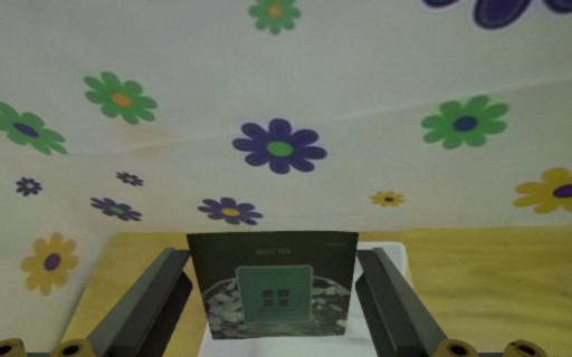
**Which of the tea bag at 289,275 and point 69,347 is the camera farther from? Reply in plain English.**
Of the tea bag at 289,275 and point 69,347, the more remote from the camera is the tea bag at 289,275.

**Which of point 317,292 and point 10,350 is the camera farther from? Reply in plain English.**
Of point 317,292 and point 10,350, the more remote from the camera is point 317,292.

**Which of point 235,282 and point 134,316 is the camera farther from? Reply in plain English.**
Of point 235,282 and point 134,316, the more remote from the camera is point 235,282.

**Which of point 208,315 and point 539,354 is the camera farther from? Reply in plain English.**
Of point 208,315 and point 539,354, the more remote from the camera is point 208,315.

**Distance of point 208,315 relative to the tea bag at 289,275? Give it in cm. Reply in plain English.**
Between the tea bag at 289,275 and point 208,315, the distance is 5.7 centimetres.

